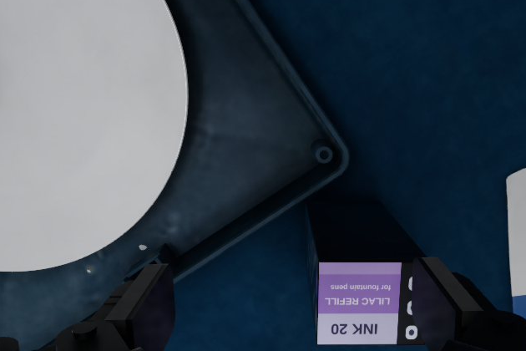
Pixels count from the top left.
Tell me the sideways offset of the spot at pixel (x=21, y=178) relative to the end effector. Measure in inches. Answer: 6 left
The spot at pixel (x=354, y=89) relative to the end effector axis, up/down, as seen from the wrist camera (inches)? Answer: 2 up
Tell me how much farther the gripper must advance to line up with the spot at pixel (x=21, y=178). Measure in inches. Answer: 5
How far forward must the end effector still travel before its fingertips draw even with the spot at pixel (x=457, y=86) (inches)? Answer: 6
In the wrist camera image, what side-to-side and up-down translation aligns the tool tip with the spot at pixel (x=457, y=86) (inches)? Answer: 4 right / 2 up
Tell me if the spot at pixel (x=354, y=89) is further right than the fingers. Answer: yes
